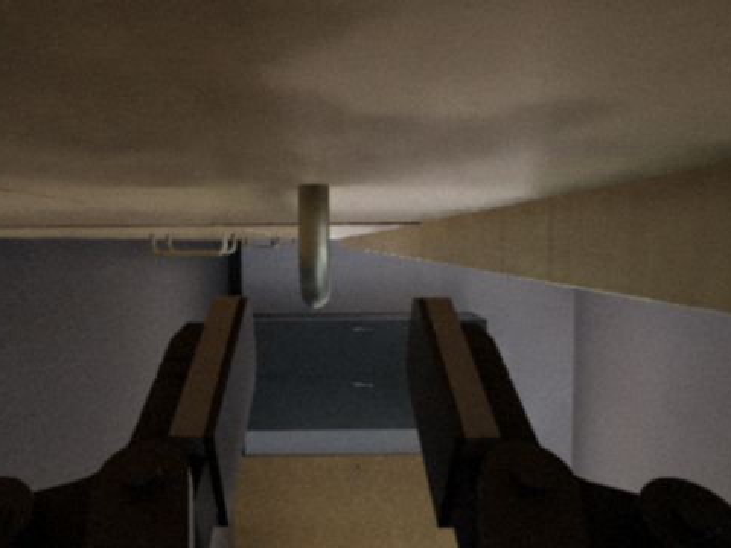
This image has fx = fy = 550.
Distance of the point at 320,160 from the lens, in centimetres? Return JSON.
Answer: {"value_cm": 9.2}
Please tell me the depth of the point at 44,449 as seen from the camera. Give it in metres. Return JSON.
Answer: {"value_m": 1.395}
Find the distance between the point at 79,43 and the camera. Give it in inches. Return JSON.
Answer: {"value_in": 1.4}
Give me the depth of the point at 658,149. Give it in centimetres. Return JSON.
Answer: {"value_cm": 8.8}
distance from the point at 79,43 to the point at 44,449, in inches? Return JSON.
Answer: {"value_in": 65.7}
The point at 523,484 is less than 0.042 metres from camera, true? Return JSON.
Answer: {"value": false}
